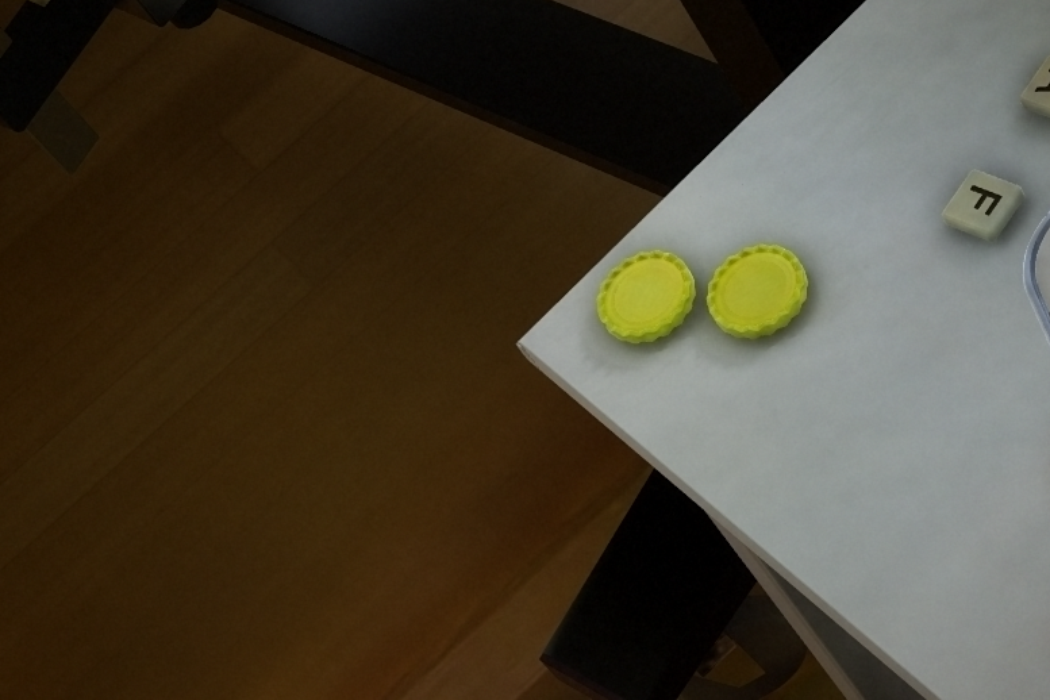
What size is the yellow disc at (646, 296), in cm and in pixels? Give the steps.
Real span ≈ 3.2 cm
Opposite edges: (608, 330), (684, 263)
Span in pixels = sqrt((684 - 608)^2 + (330 - 263)^2) = 101 px
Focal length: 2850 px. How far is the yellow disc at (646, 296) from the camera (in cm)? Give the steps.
Depth = focal length * real span / span in pixels = 2850 * 3.2 / 101 = 90.3 cm
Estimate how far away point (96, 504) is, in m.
1.791
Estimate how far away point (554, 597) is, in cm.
162.4
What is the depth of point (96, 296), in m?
1.892
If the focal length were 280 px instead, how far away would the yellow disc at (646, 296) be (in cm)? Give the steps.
Depth = focal length * real span / span in pixels = 280 * 3.2 / 101 = 8.9 cm
